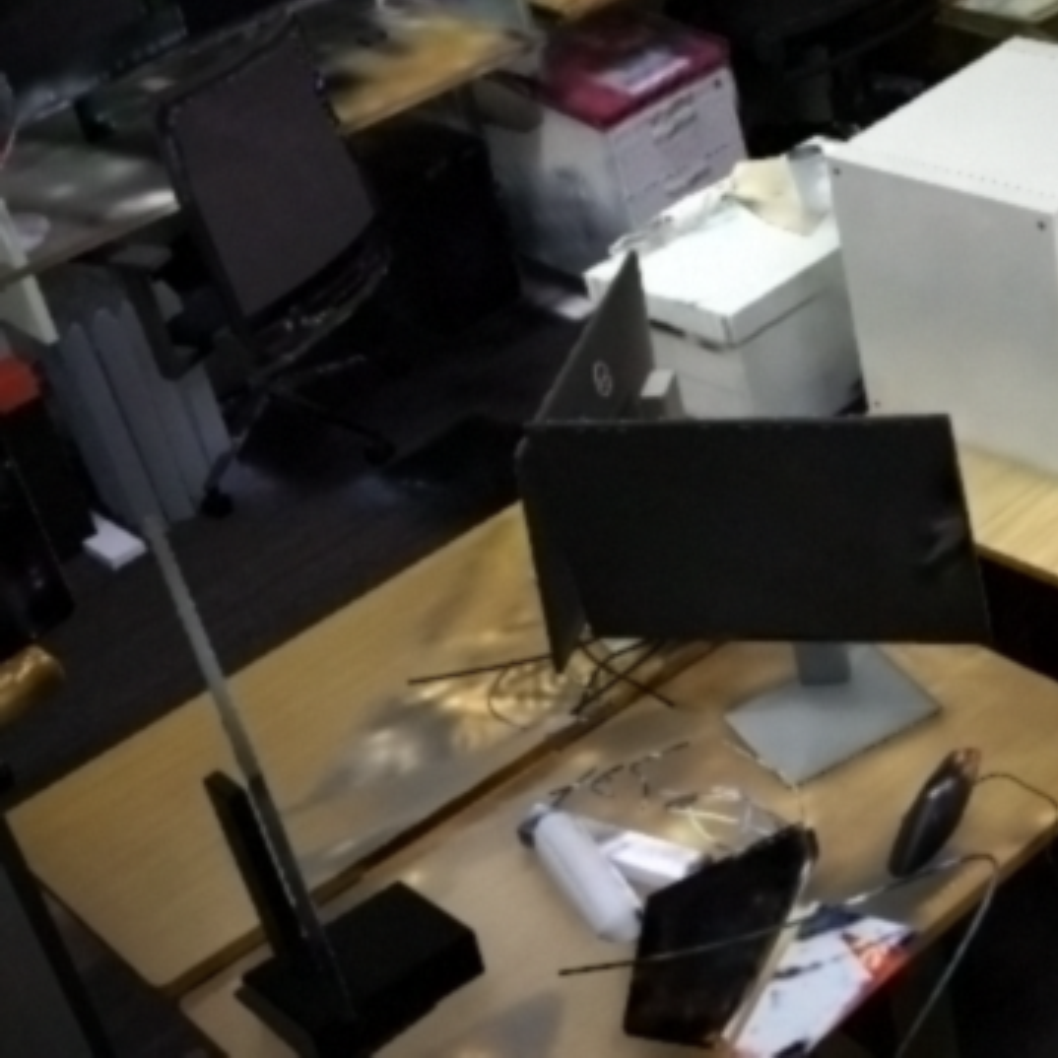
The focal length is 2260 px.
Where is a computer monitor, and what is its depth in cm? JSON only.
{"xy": [778, 568], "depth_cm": 275.3}
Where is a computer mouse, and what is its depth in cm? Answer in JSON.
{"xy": [932, 820], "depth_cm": 268.4}
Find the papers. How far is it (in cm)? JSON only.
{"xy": [793, 1026], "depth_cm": 247.6}
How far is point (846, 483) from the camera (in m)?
2.64
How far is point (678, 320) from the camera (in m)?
3.43
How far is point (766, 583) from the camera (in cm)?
277.3
